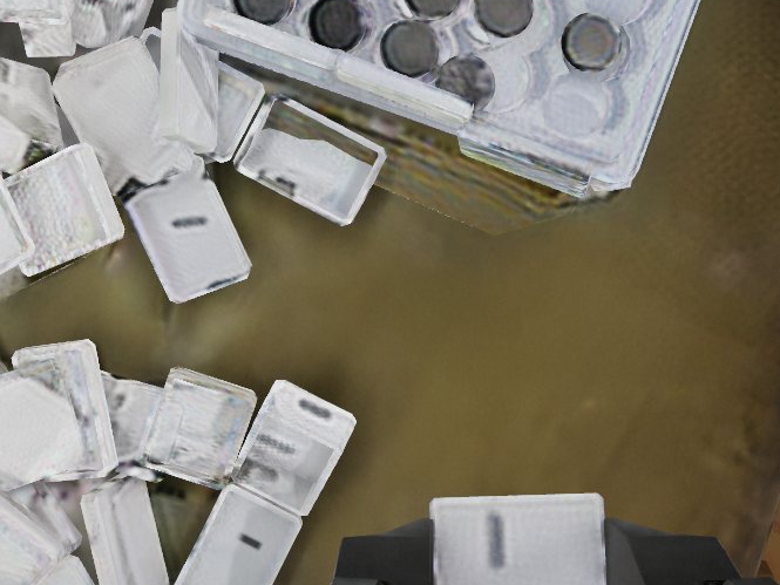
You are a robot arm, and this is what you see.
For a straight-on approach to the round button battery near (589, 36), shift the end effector 1.6 cm to the right and 8.3 cm up.
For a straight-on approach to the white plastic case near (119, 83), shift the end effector 7.3 cm to the left and 7.4 cm up.
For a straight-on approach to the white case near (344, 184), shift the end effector 3.2 cm to the left and 5.3 cm up.
